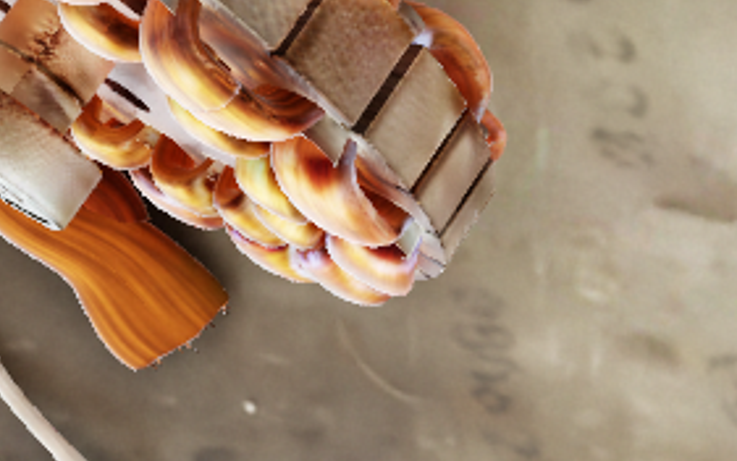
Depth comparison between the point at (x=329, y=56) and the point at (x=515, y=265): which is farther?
The point at (x=515, y=265).
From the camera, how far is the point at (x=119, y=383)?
322 millimeters.
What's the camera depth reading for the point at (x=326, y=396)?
314 millimeters.
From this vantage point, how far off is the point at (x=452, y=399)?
308 millimeters.
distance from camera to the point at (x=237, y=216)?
233 millimeters.
